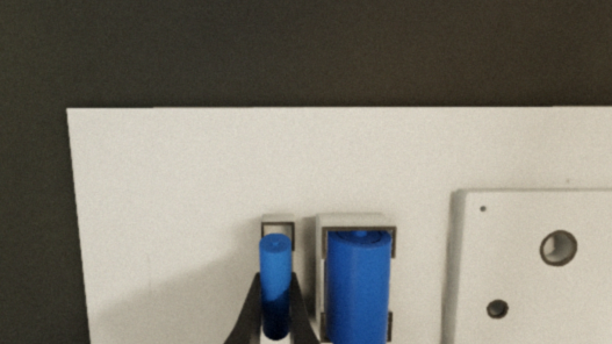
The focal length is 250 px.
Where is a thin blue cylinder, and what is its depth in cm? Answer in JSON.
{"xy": [279, 253], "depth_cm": 10.4}
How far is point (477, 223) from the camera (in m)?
0.14
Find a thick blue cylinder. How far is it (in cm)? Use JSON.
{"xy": [353, 327], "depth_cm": 12.1}
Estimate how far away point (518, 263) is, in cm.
14.3
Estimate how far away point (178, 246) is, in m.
0.15
